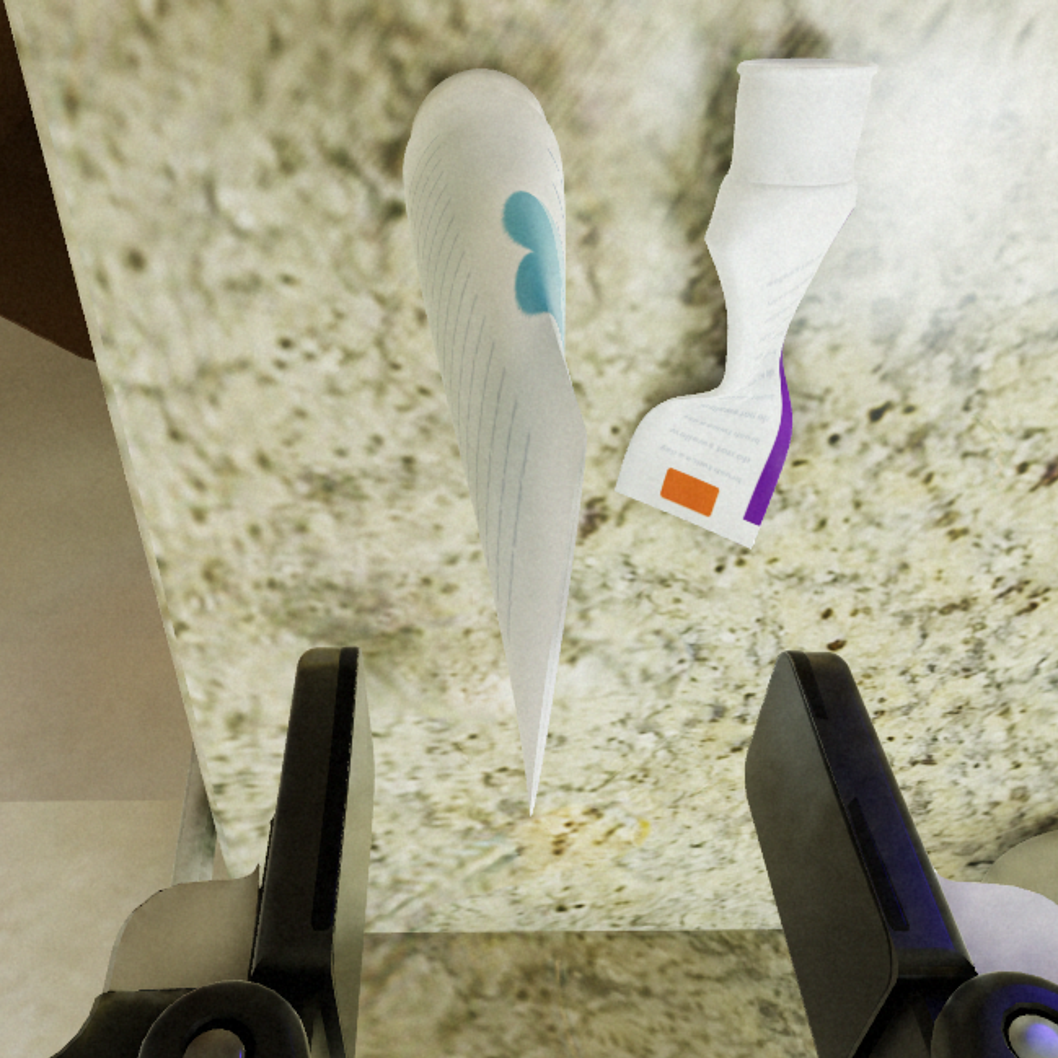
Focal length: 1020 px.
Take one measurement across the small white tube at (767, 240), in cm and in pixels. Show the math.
Actual size ≈ 13.2 cm
Edge pixels: (686, 519), (821, 58)
Size in pixels = √((821 − 686)² + (519 − 58)²) = 480 px
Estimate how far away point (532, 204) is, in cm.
16.4
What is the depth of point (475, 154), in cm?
19.0
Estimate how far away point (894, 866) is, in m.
0.085
